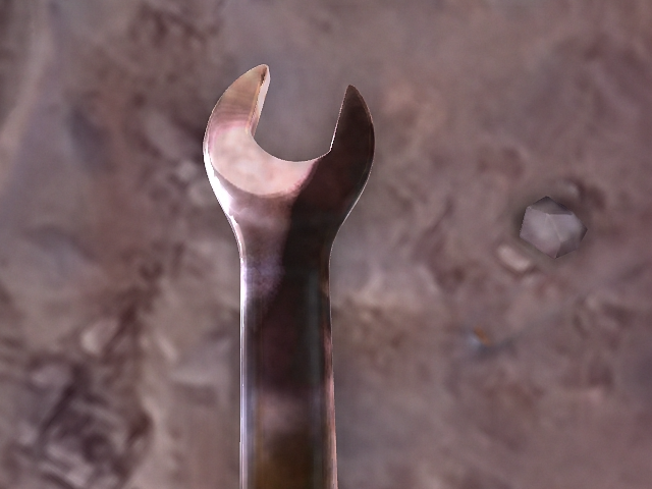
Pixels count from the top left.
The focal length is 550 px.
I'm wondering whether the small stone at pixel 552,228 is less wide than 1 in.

Yes.

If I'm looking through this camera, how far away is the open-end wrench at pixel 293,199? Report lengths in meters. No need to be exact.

0.09 m.

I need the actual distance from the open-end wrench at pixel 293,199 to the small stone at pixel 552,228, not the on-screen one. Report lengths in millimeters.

62 mm.

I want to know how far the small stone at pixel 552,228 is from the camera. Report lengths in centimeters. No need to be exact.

12 cm.

